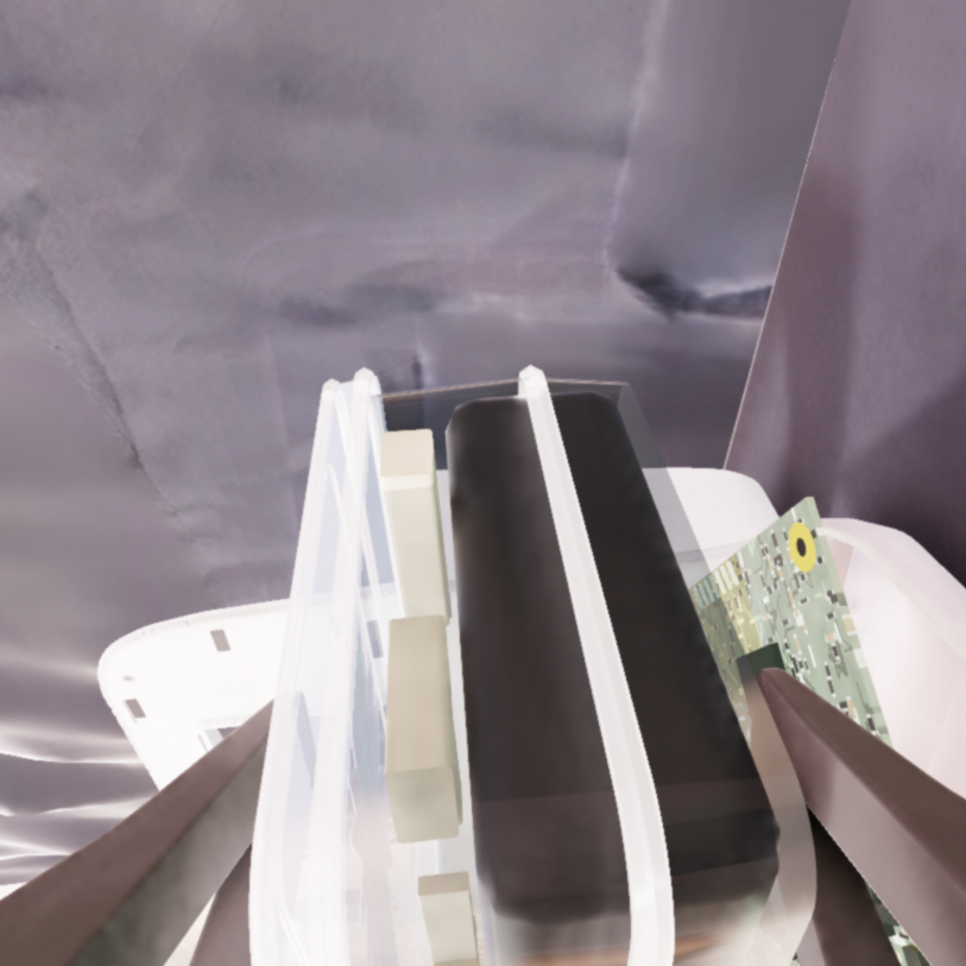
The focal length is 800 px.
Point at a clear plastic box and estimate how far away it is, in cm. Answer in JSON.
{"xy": [467, 889], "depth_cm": 7.8}
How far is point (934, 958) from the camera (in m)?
0.063
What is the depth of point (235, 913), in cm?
9.2
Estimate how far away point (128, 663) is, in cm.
25.8
